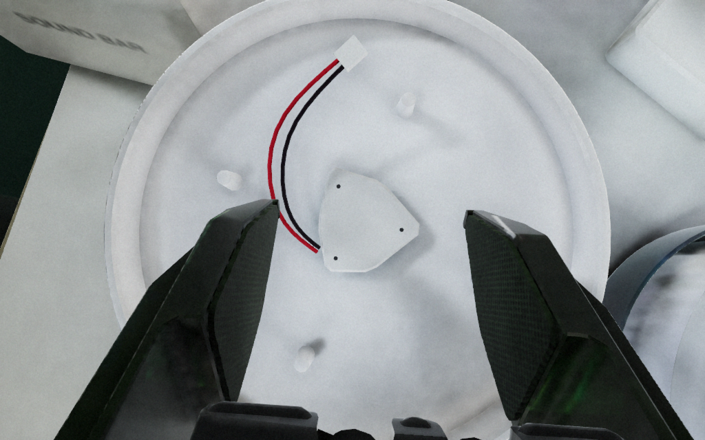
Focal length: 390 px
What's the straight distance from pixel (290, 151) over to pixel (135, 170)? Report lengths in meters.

0.054 meters

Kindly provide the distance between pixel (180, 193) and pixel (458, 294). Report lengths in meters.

0.110 meters

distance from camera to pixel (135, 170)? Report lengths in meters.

0.138 meters

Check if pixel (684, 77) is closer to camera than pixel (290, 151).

no

